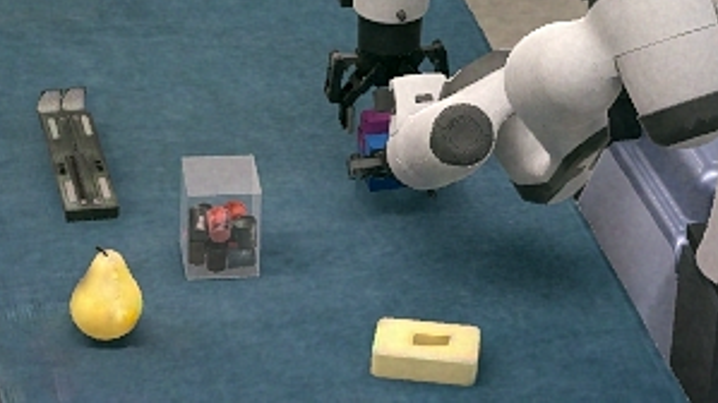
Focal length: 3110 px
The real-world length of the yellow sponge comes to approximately 0.11 m.
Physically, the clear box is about 0.14 m in length.
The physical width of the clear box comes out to 0.09 m.
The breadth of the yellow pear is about 0.07 m.
